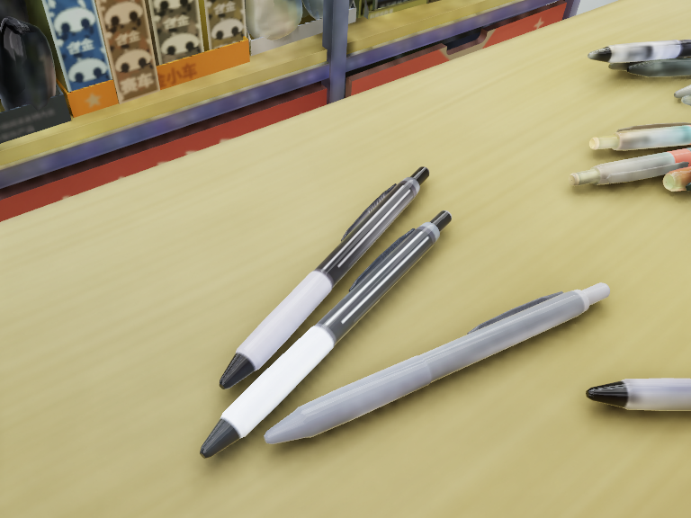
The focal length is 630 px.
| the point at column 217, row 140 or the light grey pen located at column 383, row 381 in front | the light grey pen located at column 383, row 381 |
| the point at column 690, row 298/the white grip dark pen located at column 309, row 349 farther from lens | the point at column 690, row 298 |
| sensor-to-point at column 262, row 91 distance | 111 cm |
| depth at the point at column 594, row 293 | 24 cm |
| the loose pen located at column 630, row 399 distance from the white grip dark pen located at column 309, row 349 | 11 cm |
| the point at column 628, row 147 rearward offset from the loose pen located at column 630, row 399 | 11 cm |
